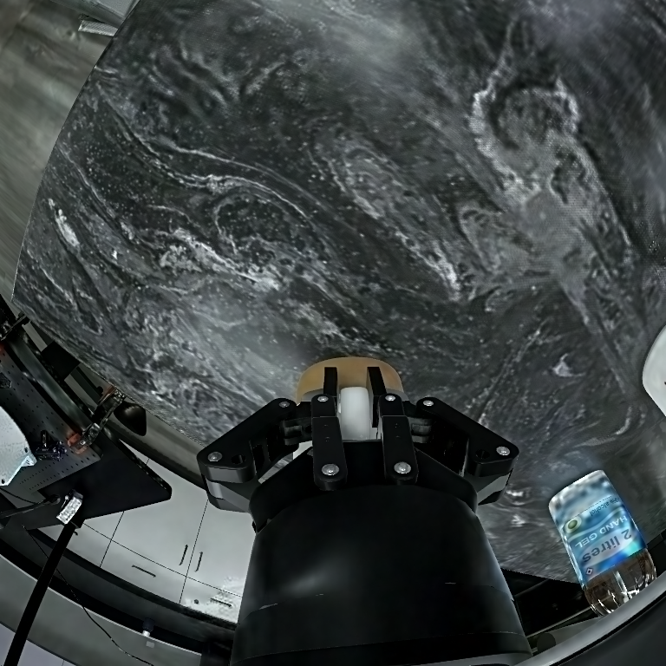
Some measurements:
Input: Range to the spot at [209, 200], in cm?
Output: 23.2 cm.
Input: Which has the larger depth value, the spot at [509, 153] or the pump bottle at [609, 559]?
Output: The pump bottle at [609, 559].
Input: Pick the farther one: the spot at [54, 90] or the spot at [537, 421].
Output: The spot at [54, 90].
